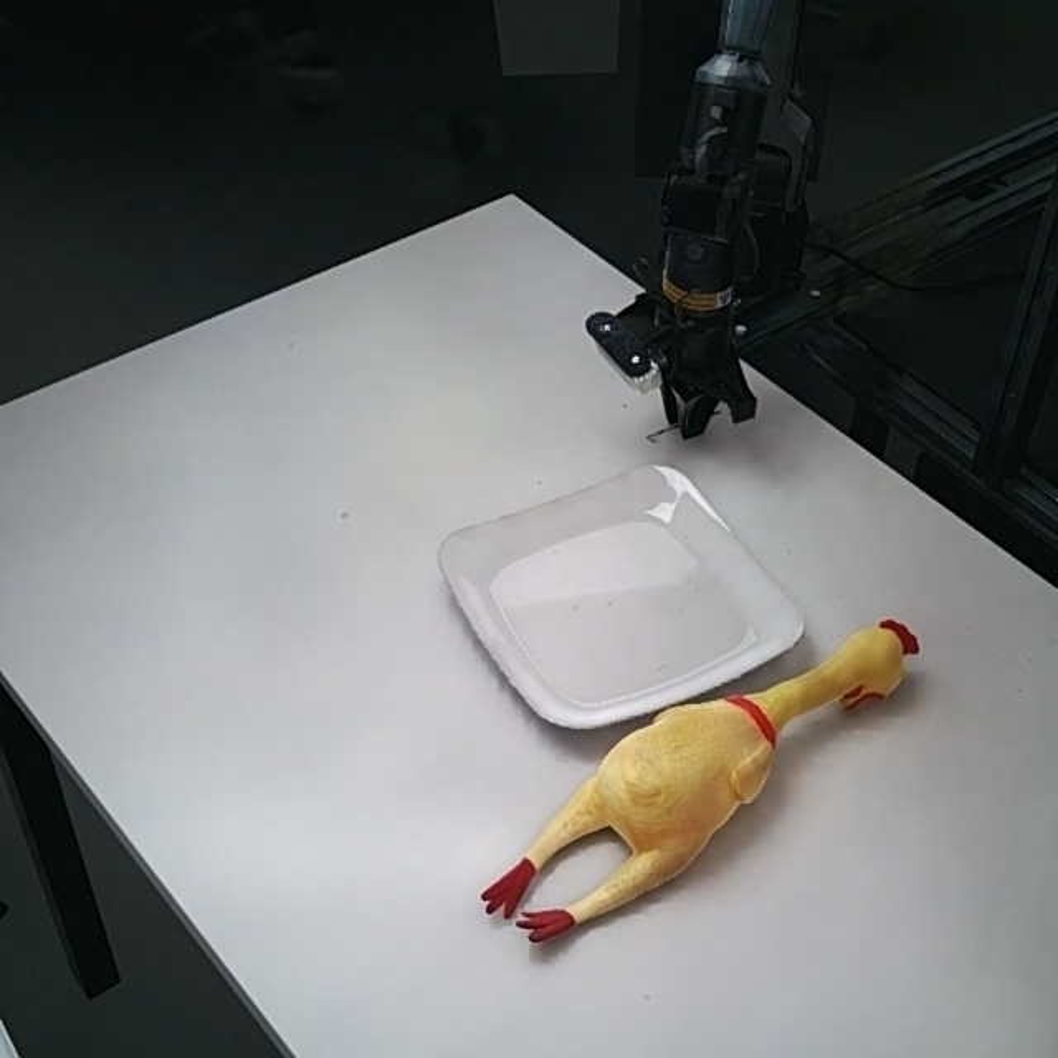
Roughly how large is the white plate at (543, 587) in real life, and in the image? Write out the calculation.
True size ≈ 23.0 cm
Edge pixels: (482, 646), (750, 553)
Apparent size = √((750 - 482)² + (646 - 553)²) = 284 px
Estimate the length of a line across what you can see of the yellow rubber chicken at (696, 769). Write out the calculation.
True size ≈ 8.4 cm
Edge pixels: (654, 719), (733, 813)
Apparent size = √((733 - 654)² + (813 - 719)²) = 123 px
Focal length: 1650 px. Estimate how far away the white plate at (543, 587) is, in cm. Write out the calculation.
Depth = focal length × true size / apparent size = 1650 × 23.0 / 284 = 133.6 cm
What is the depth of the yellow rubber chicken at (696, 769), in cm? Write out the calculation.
Depth = focal length × true size / apparent size = 1650 × 8.4 / 123 = 112.7 cm
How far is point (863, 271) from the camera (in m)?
1.60
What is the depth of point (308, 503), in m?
1.37
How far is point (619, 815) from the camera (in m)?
1.10
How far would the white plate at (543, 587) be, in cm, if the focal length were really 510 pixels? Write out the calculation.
Depth = focal length × true size / apparent size = 510 × 23.0 / 284 = 41.3 cm
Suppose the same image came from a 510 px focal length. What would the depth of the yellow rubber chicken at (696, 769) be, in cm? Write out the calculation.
Depth = focal length × true size / apparent size = 510 × 8.4 / 123 = 34.8 cm
